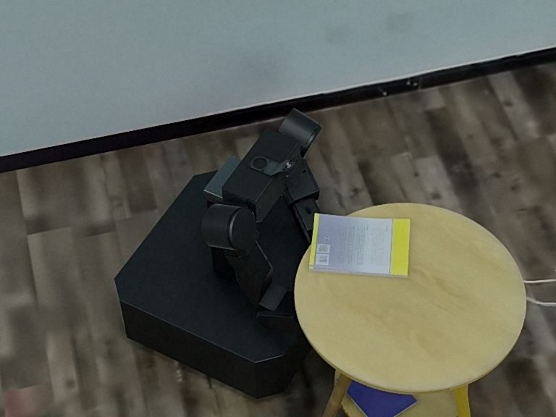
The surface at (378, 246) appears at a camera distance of 3.47 m.
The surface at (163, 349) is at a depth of 4.07 m.
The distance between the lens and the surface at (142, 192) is 4.59 m.
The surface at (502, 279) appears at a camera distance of 3.42 m.
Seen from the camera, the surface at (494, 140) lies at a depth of 4.70 m.
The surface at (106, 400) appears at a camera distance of 4.05 m.
